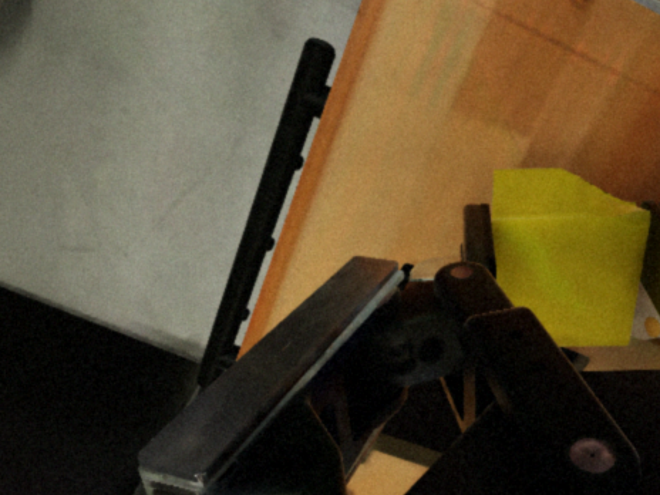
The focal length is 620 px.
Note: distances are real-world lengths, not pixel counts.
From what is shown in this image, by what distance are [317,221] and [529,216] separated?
0.345 ft

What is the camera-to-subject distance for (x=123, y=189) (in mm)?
952

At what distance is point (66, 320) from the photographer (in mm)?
1045

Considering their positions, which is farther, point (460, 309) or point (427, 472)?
point (460, 309)

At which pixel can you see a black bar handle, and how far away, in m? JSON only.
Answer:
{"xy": [270, 187], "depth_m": 0.302}

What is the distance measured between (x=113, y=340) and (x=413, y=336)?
0.985 meters

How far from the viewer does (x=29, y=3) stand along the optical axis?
0.852 m

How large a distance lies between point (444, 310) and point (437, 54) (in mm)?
112

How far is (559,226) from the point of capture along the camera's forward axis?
0.147 meters

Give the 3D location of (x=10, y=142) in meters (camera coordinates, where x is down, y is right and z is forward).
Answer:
(-0.136, -0.400, 0.954)

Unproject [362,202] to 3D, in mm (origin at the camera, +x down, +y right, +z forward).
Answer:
(-16, 14, 232)

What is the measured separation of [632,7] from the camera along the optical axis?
178 mm

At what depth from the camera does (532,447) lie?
0.075 m

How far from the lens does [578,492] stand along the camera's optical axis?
0.219ft

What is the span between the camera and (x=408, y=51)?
0.662 feet

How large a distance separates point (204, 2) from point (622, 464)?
813 mm
